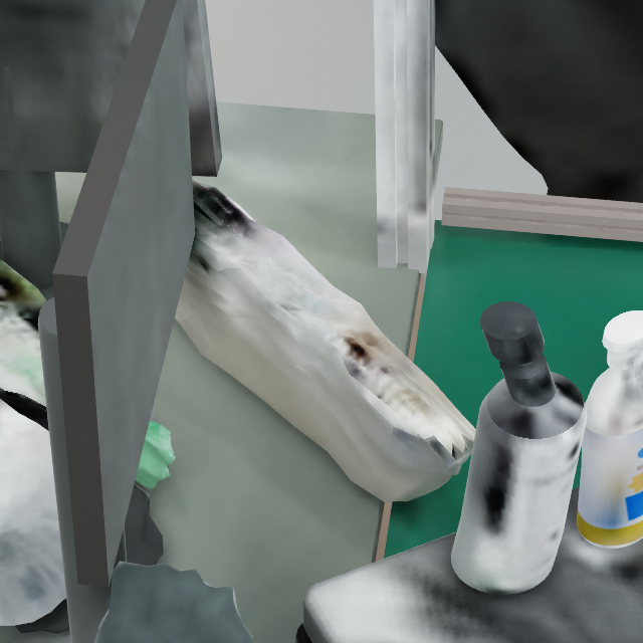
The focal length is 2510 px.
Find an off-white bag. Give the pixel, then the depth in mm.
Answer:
[309, 332], 1931 mm

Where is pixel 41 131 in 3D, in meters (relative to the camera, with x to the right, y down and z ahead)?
(-0.227, -0.154, 2.035)

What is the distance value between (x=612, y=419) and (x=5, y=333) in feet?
1.874

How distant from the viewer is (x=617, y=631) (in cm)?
171.0

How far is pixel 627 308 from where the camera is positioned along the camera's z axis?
2.144 m

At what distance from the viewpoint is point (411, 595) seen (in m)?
1.735

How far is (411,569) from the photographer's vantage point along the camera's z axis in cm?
175.3

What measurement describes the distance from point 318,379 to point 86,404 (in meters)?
0.496

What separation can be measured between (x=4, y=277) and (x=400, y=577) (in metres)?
0.506

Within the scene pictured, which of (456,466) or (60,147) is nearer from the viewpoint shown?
(456,466)

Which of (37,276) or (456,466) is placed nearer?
(456,466)

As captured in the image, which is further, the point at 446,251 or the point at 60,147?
the point at 446,251

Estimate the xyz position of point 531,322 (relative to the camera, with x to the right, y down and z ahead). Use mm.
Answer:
(136, 0, 1617)

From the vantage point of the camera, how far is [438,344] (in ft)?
6.928

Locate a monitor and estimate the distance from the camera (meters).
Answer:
(89,406), 1.483 meters

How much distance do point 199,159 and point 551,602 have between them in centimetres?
52.0

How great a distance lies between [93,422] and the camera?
149.1 cm

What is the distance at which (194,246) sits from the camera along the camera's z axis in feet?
6.556

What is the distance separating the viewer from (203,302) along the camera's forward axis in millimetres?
2047

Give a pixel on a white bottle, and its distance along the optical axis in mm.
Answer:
[521, 455], 1625 mm
